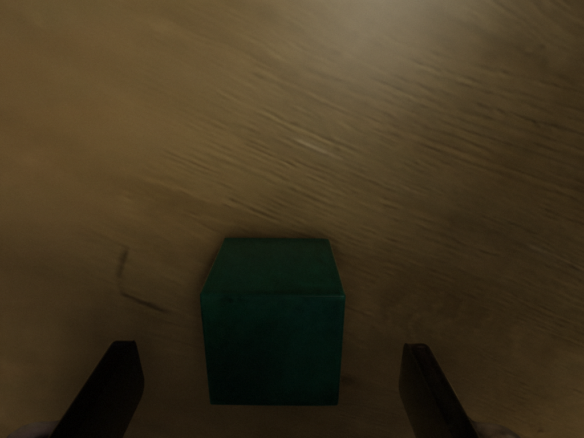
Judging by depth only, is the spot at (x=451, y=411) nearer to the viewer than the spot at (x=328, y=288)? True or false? true
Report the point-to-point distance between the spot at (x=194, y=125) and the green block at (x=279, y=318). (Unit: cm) 8.7
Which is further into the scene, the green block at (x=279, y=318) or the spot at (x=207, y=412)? spot at (x=207, y=412)
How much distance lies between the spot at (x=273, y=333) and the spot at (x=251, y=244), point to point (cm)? 4.6
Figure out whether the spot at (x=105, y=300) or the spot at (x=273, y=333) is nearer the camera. spot at (x=273, y=333)
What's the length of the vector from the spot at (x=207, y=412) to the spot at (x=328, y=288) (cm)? 13.6
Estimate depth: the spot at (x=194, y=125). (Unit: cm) 14.6
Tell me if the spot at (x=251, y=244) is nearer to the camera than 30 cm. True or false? true
